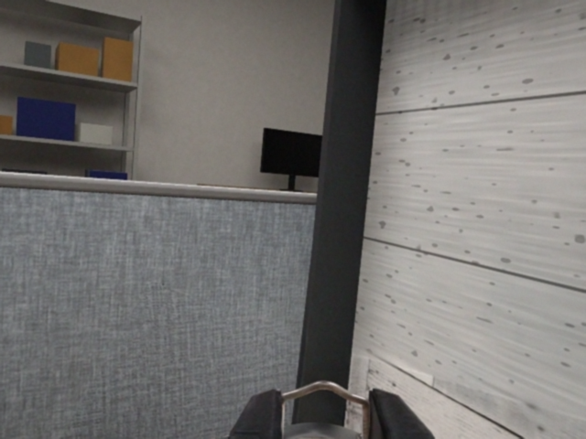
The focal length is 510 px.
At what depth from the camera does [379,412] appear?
0.603 ft

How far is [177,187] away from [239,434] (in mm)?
288

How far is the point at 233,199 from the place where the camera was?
45.3cm

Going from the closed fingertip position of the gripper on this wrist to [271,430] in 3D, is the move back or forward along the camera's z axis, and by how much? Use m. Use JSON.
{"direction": "back", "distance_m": 0.032}

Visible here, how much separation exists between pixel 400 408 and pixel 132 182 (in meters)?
0.298

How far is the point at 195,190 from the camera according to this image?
0.434m

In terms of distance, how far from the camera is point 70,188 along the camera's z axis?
1.270ft

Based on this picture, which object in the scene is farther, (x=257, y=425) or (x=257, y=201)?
(x=257, y=201)

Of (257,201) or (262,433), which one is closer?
(262,433)

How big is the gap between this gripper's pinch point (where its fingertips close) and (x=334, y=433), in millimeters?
16

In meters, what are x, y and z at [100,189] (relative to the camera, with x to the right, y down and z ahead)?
(-0.150, -0.023, 0.397)

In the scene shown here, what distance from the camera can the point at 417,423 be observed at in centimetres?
17.4

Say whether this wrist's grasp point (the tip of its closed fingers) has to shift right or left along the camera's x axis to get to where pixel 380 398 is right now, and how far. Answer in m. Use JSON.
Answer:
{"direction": "right", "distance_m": 0.021}

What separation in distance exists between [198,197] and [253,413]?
0.278 meters

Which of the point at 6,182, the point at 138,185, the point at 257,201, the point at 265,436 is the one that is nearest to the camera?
the point at 265,436

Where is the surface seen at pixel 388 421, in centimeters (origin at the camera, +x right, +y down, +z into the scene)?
(3.3, 6.9, 17.6)

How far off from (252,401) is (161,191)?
0.265 metres

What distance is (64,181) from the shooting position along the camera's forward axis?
0.385 metres

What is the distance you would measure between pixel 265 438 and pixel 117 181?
29.1cm

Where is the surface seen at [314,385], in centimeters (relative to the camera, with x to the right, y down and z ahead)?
(0.8, 6.2, 19.2)

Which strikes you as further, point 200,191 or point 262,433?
point 200,191

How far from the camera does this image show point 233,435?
167mm

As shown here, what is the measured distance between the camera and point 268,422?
0.575 feet

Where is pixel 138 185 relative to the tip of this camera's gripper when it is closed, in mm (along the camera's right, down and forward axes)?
(-136, -104, 210)

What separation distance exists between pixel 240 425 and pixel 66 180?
0.280m

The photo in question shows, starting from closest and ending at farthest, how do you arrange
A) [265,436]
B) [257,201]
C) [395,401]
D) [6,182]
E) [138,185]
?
[265,436] < [395,401] < [6,182] < [138,185] < [257,201]

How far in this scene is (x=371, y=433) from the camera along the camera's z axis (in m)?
0.198
